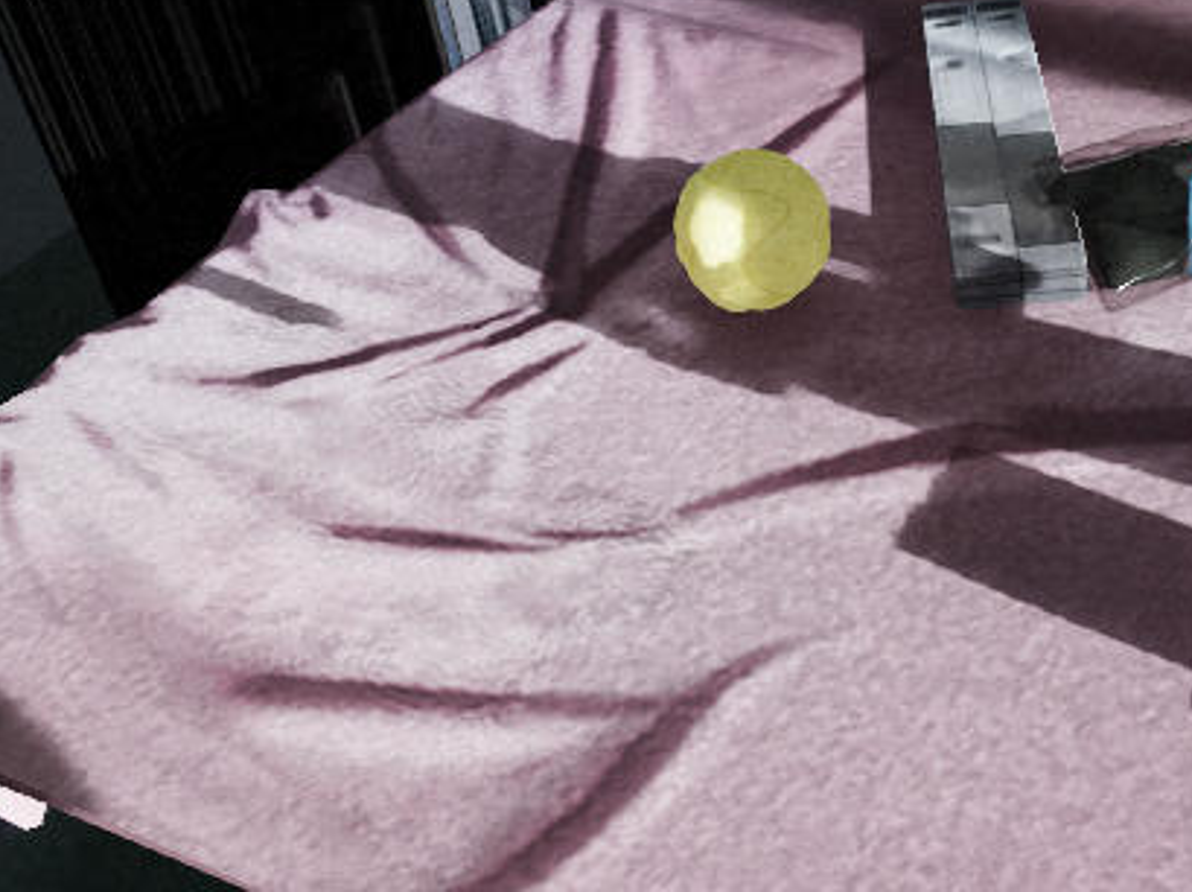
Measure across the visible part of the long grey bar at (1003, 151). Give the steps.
Real size: about 5.6 cm
Edges: (938, 159), (1057, 145)
Size in pixels = sqrt((1057 - 938)^2 + (159 - 145)^2) = 120 px
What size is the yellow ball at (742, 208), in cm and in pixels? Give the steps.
Real size: about 6.7 cm
Edges: (717, 157), (788, 299)
Size in pixels = sqrt((788 - 717)^2 + (299 - 157)^2) = 159 px
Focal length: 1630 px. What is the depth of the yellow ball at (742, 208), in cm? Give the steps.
Depth = focal length * real size / size in pixels = 1630 * 6.7 / 159 = 68.7 cm
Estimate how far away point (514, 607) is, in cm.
57.9
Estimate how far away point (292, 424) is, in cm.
69.2
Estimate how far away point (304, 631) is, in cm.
57.5
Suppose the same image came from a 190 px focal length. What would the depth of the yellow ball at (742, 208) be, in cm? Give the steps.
Depth = focal length * real size / size in pixels = 190 * 6.7 / 159 = 8.0 cm
